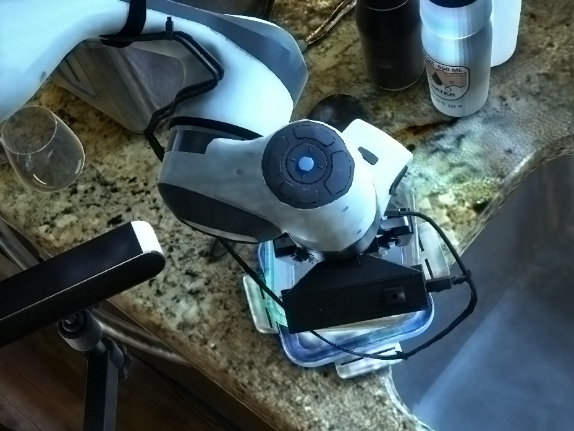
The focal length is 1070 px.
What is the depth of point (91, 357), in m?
0.879
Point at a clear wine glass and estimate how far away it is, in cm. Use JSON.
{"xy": [41, 140], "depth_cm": 130.1}
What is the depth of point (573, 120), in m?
1.222
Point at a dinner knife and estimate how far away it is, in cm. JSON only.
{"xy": [329, 23], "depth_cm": 131.6}
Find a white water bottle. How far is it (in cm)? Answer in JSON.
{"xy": [446, 61], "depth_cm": 114.2}
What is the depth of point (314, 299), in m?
0.976
